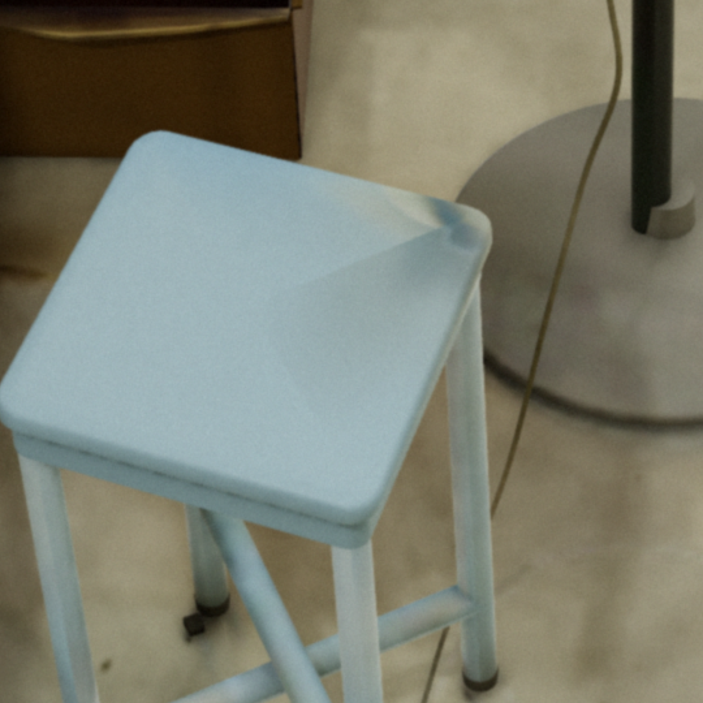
greater camera distance (the pale blue stool at (172, 310), the open carton at (52, 24)): the open carton
foreground pick, the point at (439, 297) vs the point at (288, 104): the point at (439, 297)
measured depth of the thin brown cable at (616, 85): 379 cm
nearer the camera, the point at (210, 202) or the point at (156, 123): the point at (210, 202)
range to the floor fan at (654, 324): 408 cm
